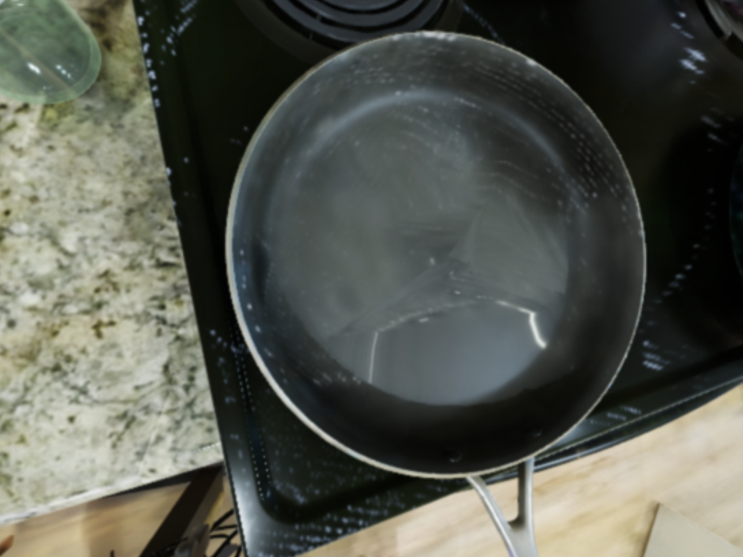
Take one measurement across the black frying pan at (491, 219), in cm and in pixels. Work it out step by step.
Physical size ≈ 27.5 cm
Opposite edges: (372, 464), (499, 43)
Size in the image = sqrt((499 - 372)^2 + (464 - 43)^2) = 440 px
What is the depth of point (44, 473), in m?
0.232
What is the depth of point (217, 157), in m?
0.226
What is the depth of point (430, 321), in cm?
24.6
